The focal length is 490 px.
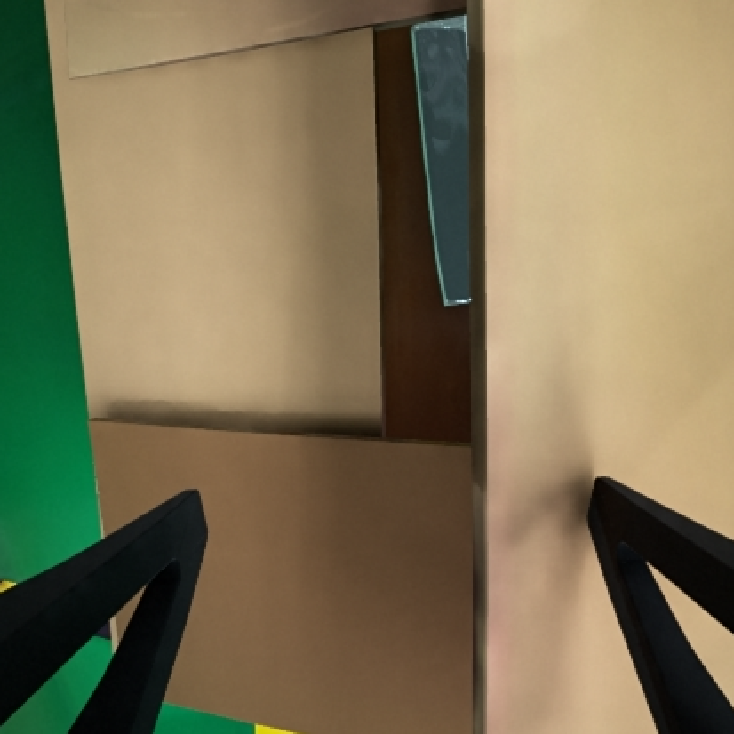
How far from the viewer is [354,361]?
249 mm

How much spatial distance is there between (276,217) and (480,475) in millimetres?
193

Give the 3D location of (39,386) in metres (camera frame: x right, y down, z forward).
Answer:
(-0.487, 0.027, 0.795)

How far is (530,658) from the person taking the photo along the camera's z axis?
11.2 cm

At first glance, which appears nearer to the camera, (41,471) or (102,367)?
(102,367)

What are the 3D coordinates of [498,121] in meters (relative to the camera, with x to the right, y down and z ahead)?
(0.026, -0.047, 0.090)

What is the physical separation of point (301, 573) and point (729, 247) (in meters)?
0.244

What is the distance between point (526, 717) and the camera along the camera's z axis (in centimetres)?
11.4

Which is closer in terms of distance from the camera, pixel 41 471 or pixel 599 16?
pixel 599 16

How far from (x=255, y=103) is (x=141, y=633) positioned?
0.771 ft

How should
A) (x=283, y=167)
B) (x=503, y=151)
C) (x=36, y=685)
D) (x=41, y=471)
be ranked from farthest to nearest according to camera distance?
(x=41, y=471) > (x=283, y=167) > (x=503, y=151) > (x=36, y=685)

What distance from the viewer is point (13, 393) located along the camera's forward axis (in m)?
0.817

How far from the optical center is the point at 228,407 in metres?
0.279

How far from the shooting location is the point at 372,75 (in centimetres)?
22.3

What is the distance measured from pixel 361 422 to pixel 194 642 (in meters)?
0.175

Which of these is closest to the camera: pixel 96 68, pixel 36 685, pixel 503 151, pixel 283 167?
pixel 36 685

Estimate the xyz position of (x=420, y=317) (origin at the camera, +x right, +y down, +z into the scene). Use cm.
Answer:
(6.5, -5.8, 54.8)

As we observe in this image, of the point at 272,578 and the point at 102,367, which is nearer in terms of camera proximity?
the point at 272,578

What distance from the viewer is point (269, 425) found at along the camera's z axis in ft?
0.892

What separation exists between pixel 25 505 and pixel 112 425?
703mm

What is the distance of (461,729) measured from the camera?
255mm

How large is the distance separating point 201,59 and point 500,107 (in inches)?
8.76

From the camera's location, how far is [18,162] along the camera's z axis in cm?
74.5
